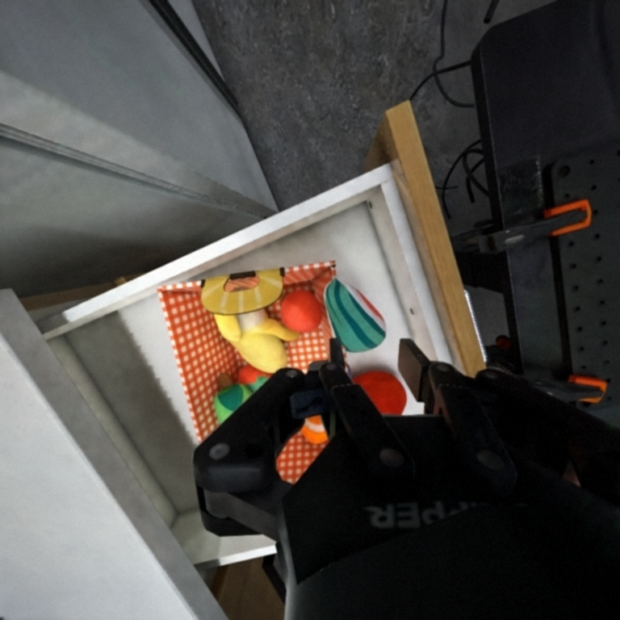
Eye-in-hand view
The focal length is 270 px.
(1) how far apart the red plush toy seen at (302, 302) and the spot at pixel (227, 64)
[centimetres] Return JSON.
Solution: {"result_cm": 107.4}
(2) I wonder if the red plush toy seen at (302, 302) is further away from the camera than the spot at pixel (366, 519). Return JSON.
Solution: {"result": true}
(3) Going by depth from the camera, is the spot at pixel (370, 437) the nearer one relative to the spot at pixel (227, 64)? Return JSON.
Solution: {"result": true}
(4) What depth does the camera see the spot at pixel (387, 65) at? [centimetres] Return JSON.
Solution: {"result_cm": 88.8}
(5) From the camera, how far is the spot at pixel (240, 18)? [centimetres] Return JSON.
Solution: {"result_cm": 88.5}
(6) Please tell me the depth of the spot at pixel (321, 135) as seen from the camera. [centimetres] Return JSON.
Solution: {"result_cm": 95.2}
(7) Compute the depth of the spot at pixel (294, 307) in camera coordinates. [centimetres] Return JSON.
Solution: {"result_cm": 30.4}
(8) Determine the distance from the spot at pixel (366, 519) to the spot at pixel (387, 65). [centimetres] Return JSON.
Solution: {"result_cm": 122.1}
